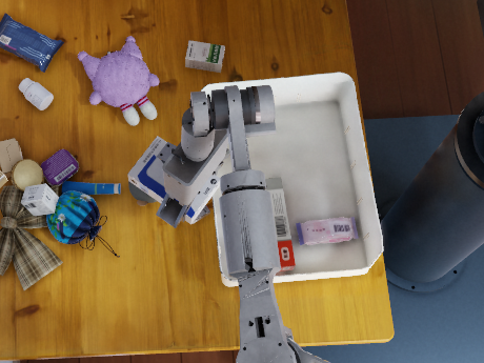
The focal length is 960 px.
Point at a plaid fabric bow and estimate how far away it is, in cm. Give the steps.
Position in the image: (28, 266)
Opposite edges: (0, 193), (32, 283)
Span in the image = sqrt((32 - 0)^2 + (283 - 193)^2) = 96 px
True span: about 14.8 cm
Depth = focal length * true span / span in the image = 960 * 14.8 / 96 = 148.0 cm
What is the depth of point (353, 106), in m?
1.499
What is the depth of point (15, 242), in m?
1.503
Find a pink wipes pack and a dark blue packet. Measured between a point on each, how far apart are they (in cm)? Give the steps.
Pink wipes pack: pixel (347, 226), depth: about 147.0 cm
Dark blue packet: pixel (42, 57), depth: about 160.9 cm
Gap across the image: about 54.6 cm
Depth gap = 160.9 - 147.0 = 13.9 cm
Distance = sqrt(gap across the image^2 + depth gap^2) = sqrt(54.6^2 + 13.9^2) = 56.3 cm
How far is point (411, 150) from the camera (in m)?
1.943
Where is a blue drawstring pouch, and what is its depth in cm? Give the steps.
Position in the image: (75, 209)
Opposite edges: (46, 218), (101, 218)
Span in the image = 101 - 46 = 55 px
True span: about 8.5 cm
Depth = focal length * true span / span in the image = 960 * 8.5 / 55 = 148.4 cm
